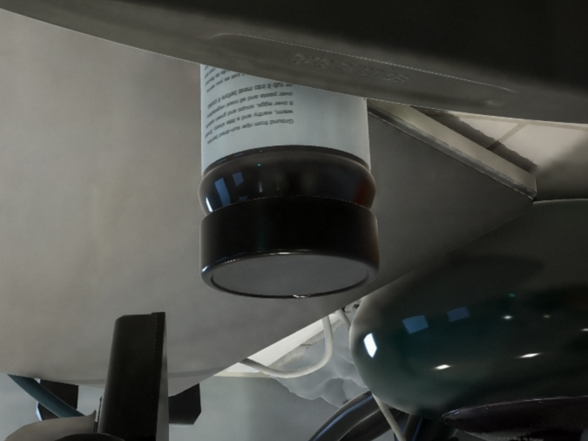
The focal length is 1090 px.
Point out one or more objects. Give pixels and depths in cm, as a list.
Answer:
- white cord [328, 351]: 58.4 cm

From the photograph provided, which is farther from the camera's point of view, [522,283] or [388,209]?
[522,283]

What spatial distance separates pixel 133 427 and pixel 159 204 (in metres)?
0.299

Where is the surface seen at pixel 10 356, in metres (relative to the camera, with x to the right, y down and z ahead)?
(-0.136, 0.065, 0.518)

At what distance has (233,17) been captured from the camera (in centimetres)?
21.5

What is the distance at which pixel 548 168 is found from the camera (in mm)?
513

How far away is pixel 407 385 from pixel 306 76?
34.6 centimetres

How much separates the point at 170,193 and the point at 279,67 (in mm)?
188

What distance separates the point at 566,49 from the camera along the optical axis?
255mm

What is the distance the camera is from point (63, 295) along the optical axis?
47.3 cm

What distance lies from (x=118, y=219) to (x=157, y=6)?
0.738 ft

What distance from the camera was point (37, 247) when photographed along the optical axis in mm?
430

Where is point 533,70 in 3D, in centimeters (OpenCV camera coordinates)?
(5.4, -3.4, 25.0)

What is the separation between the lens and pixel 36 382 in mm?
552

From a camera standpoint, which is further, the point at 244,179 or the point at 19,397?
the point at 19,397

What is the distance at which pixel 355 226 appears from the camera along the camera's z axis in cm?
25.9

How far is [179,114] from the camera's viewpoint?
14.63 inches
